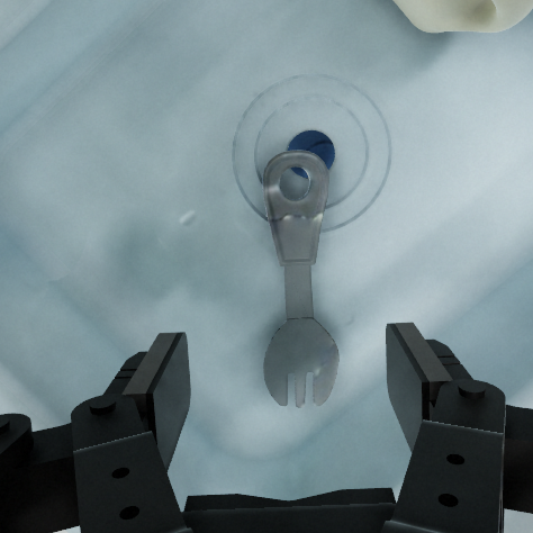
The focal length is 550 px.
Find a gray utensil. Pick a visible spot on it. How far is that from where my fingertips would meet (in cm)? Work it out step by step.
Where the fingertips would meet: at (287, 365), depth ≈ 14.9 cm
Gray utensil: at (297, 228), depth ≈ 20.7 cm
Forward = object depth - fingertip depth = 20.7 - 14.9 = 5.8 cm
Right of the fingertips ≈ 0.5 cm
Down from the fingertips ≈ -3.4 cm
Total distance = sqrt(forward^2 + right^2 + down^2) = sqrt(5.8^2 + 0.5^2 + (-3.4)^2) = 6.7 cm
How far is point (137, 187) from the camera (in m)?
0.205
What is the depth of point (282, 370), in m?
0.218
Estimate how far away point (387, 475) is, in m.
0.175
